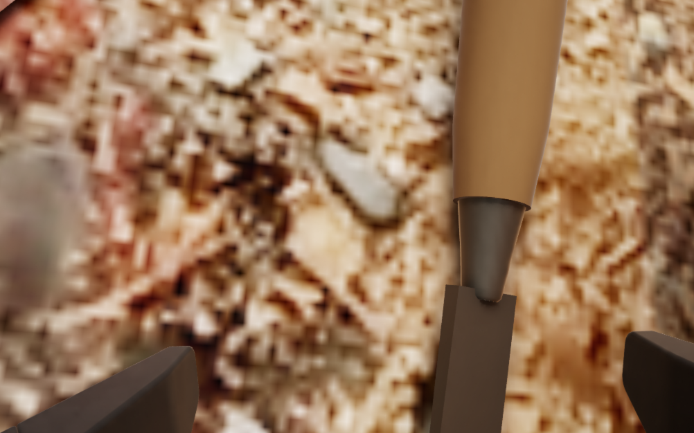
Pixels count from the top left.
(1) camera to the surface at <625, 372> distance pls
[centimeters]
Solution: 10.5 cm
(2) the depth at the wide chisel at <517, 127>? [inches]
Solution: 7.1 in
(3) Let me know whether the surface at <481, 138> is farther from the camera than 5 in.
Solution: yes
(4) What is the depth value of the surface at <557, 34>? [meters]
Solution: 0.189 m
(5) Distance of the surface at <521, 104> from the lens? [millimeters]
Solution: 181 mm
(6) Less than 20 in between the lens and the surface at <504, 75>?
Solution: yes
